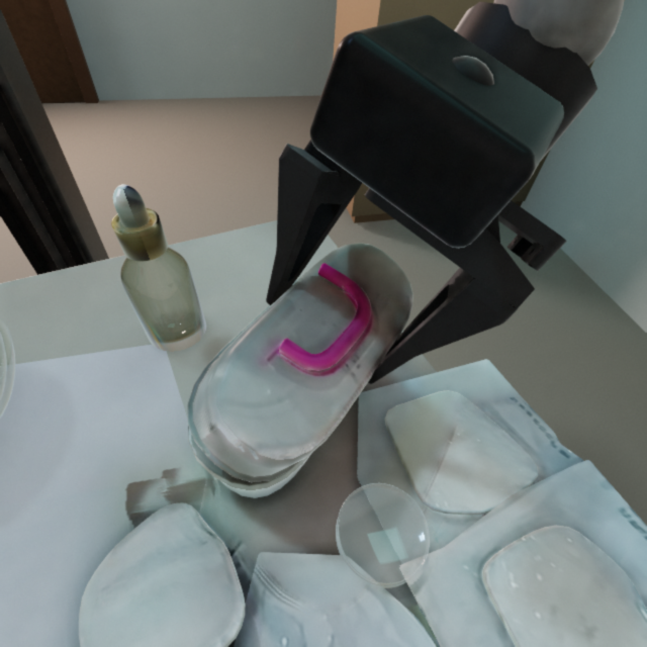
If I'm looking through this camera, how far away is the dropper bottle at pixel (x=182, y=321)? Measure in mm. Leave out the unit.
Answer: 264
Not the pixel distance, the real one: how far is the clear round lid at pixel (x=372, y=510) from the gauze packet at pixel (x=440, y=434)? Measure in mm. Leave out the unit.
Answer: 64
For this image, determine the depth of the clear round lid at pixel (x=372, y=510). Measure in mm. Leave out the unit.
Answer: 214
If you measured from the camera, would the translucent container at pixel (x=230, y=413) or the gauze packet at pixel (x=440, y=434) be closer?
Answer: translucent container
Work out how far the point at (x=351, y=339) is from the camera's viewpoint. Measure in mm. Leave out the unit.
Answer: 186
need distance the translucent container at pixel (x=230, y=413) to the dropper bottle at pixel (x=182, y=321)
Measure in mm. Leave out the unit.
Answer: 132
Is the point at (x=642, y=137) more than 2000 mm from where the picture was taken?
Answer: no
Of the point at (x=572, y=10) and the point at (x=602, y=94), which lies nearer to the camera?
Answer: point at (x=572, y=10)
